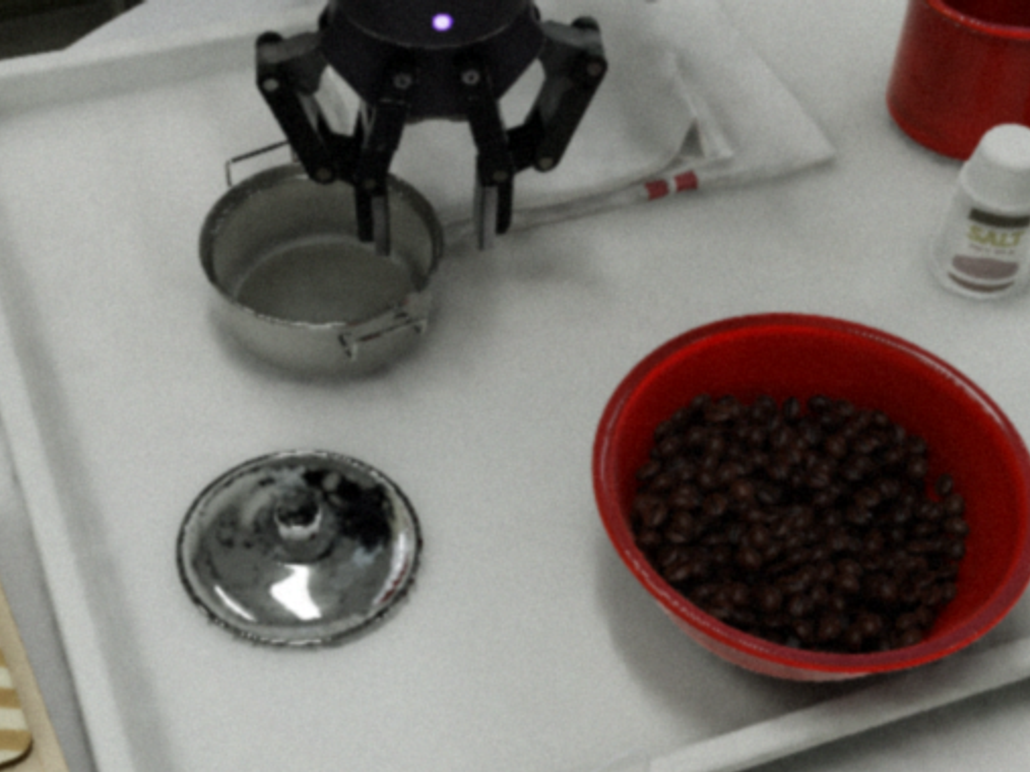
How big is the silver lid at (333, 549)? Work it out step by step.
Physical size ≈ 9.3 cm
Endpoints: (174, 549), (422, 549)
Apparent size = 422 − 174 = 248 px
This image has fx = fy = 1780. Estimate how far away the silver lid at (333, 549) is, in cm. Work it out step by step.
Distance from the camera = focal length × physical size ÷ apparent size = 1780 × 9.3 ÷ 248 = 66.8 cm
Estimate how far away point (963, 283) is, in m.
0.776
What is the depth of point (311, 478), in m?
0.685
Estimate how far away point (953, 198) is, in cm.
76.3
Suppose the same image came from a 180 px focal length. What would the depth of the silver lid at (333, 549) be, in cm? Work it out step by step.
Distance from the camera = focal length × physical size ÷ apparent size = 180 × 9.3 ÷ 248 = 6.8 cm
